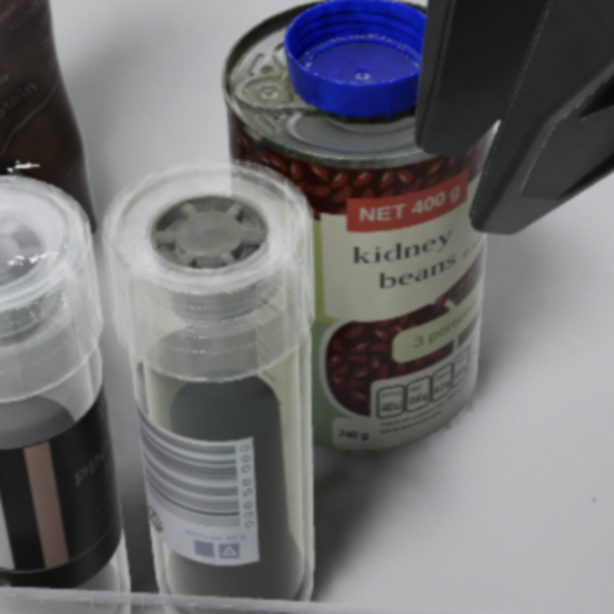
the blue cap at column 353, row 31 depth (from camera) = 47 cm
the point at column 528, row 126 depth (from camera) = 24 cm
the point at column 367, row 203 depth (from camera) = 44 cm
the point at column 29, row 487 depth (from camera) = 40 cm
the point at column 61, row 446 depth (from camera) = 40 cm
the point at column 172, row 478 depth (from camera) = 41 cm
